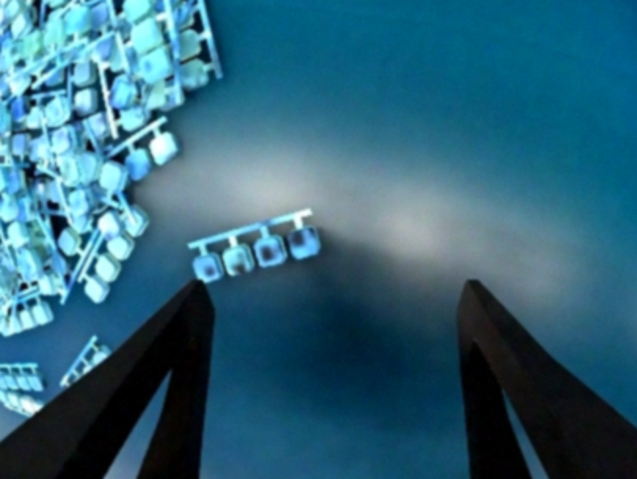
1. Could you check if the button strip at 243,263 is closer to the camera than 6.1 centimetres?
Nope
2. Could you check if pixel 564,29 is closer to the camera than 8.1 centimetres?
Nope
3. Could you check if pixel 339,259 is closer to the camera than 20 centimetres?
Yep
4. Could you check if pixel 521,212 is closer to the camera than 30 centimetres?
Yep
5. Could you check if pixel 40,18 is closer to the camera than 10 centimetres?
Nope
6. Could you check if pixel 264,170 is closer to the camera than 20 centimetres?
Yep
